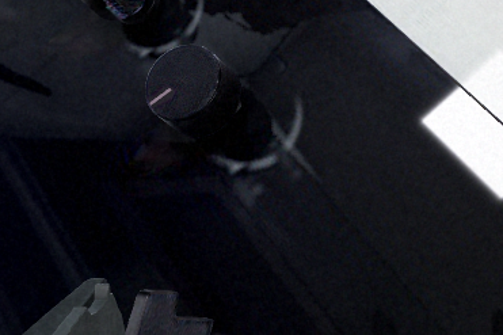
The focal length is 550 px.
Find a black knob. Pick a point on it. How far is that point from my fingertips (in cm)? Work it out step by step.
Where the fingertips would meet: pixel (334, 302), depth: about 9.6 cm
Black knob: pixel (178, 83), depth: about 25.0 cm
Forward = object depth - fingertip depth = 25.0 - 9.6 = 15.4 cm
Right of the fingertips: about -6.8 cm
Down from the fingertips: about -5.5 cm
Distance = sqrt(forward^2 + right^2 + down^2) = sqrt(15.4^2 + (-6.8)^2 + (-5.5)^2) = 17.7 cm
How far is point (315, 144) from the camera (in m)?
0.26
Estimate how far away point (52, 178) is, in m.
0.30
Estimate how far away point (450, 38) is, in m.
0.27
